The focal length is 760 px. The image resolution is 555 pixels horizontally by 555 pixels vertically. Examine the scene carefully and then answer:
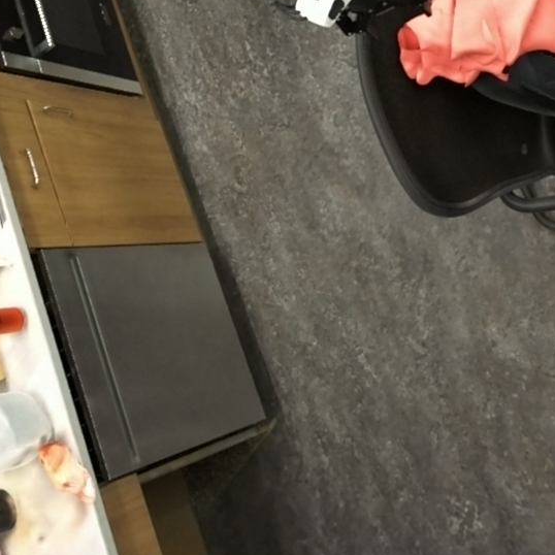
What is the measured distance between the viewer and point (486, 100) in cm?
142.1

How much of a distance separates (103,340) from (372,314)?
0.827 m

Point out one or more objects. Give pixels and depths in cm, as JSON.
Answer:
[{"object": "oven door", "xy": [60, 5], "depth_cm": 236.9}, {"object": "drawer", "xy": [38, 188], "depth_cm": 202.2}, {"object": "red can", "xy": [11, 320], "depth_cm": 183.0}, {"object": "dishwasher door", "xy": [199, 389], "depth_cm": 222.4}]

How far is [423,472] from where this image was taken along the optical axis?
229.0cm

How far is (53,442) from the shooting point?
1828 mm

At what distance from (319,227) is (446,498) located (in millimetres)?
886

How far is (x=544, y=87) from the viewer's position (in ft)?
4.266

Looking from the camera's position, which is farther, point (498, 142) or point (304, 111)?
point (304, 111)

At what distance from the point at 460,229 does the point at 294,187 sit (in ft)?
1.848

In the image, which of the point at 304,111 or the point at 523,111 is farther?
the point at 304,111

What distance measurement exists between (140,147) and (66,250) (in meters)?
0.594

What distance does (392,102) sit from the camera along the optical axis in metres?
1.278

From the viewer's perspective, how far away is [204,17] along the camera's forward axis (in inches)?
102.80

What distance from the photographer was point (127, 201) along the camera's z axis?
7.535 ft

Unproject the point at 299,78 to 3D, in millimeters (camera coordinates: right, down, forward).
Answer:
(71, -640, 2428)

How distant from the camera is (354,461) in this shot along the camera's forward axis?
240.8cm

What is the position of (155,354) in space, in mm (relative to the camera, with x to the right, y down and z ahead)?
(-341, 212, 2126)
